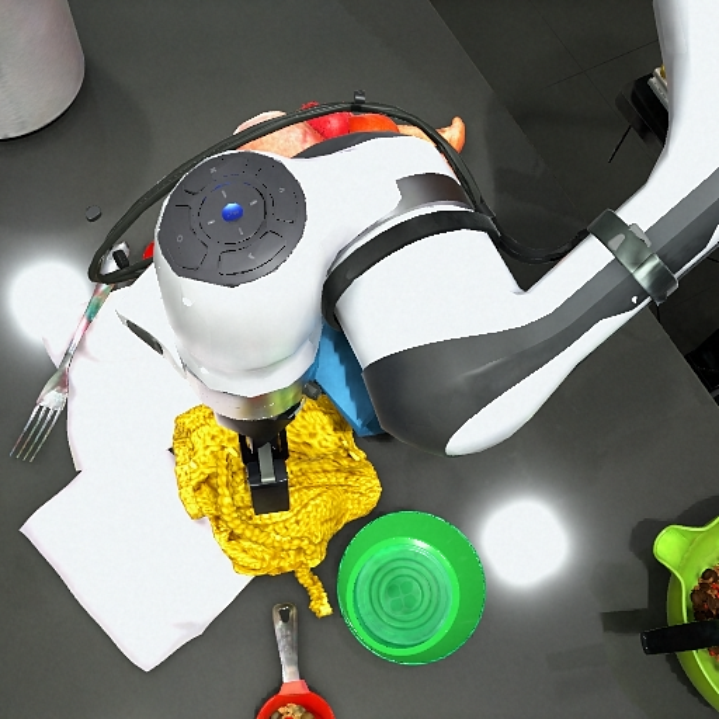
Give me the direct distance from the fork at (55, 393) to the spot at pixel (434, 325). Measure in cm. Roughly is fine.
Around 47 cm.
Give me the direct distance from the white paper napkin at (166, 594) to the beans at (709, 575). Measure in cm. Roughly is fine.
Around 45 cm.
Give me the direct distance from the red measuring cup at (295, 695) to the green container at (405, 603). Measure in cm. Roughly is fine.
Around 12 cm.
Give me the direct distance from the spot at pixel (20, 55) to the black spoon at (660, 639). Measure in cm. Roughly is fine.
Around 71 cm.
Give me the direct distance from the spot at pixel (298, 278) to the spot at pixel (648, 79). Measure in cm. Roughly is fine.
Around 83 cm.
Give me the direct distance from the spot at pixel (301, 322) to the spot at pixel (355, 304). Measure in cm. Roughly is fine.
Around 3 cm.
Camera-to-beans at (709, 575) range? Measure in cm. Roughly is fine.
Around 75 cm.
